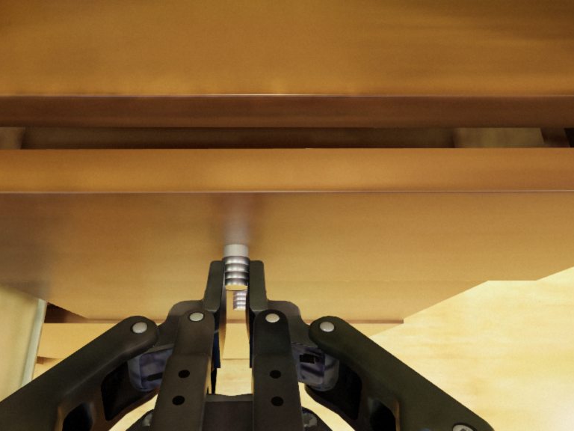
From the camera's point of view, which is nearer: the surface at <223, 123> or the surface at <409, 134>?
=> surface at <223, 123>
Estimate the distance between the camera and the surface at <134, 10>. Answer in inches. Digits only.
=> 5.5
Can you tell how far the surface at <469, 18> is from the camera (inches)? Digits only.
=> 5.9
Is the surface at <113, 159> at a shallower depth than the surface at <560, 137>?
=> yes
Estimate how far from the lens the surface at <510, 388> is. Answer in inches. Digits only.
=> 45.7
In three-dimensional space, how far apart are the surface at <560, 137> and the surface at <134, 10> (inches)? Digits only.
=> 7.5
